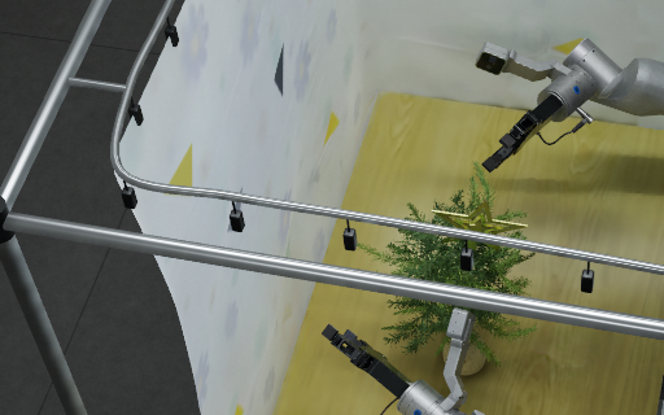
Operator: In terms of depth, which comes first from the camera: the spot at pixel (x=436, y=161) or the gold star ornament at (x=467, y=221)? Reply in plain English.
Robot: The gold star ornament at (x=467, y=221) is closer to the camera.
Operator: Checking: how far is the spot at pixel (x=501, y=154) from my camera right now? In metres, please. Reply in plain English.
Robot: That's 2.45 m.
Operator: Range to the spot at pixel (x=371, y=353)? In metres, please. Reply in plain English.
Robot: 2.32 m, roughly.
